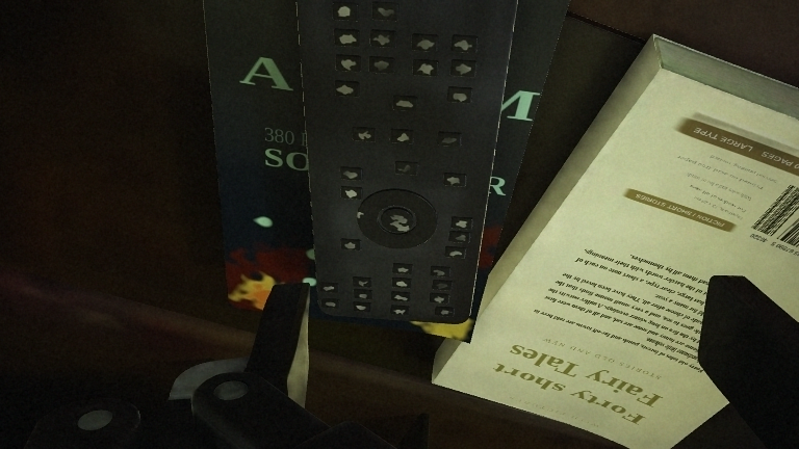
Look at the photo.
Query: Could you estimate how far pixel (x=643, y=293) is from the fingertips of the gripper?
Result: 6 in
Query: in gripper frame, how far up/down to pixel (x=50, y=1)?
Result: 2 in up
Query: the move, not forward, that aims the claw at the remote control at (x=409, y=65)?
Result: 1 in to the left, 2 in up
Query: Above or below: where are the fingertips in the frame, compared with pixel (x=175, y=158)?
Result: below
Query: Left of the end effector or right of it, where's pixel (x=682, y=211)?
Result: right
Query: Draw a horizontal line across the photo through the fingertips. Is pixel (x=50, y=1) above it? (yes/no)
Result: yes
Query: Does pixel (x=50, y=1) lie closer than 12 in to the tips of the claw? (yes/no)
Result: yes
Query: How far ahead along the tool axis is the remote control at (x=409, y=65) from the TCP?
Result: 2 in
